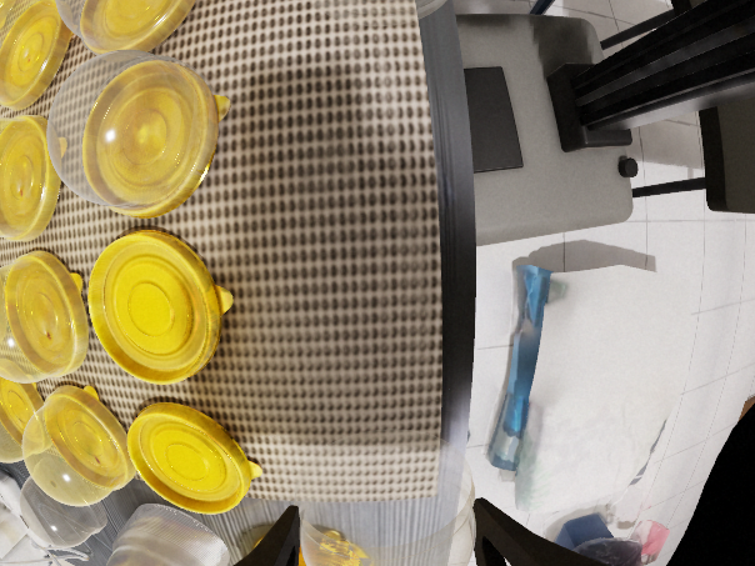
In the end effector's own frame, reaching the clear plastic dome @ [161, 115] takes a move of 74 millimeters left, 137 millimeters up and 17 millimeters forward.
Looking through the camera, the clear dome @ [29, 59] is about 109 millimeters away.
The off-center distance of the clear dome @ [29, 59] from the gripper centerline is 172 millimeters left.
